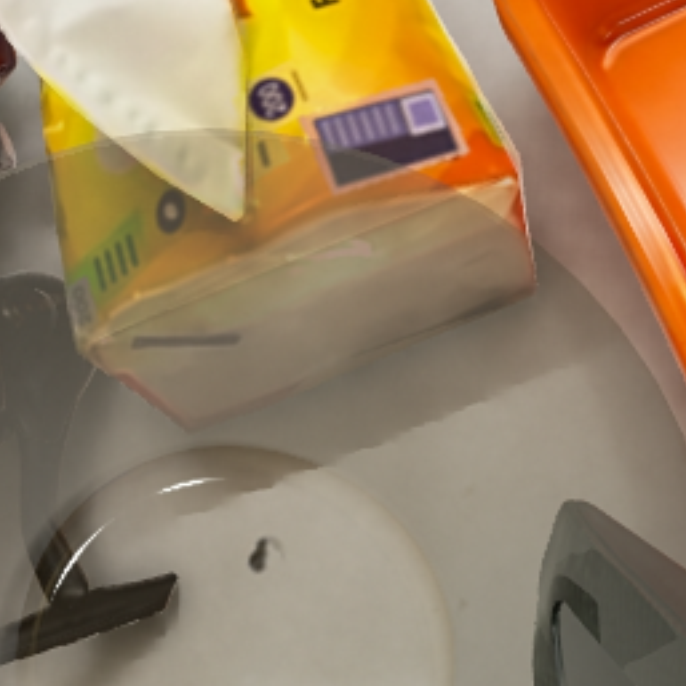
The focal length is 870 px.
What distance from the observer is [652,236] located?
165mm

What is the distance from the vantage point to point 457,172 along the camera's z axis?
172 millimetres

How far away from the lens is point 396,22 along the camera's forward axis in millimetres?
181

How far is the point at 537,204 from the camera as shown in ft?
0.739

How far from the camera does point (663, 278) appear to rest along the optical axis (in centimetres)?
16.1

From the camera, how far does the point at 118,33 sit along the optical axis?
7.09 inches

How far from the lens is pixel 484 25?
24.9 centimetres
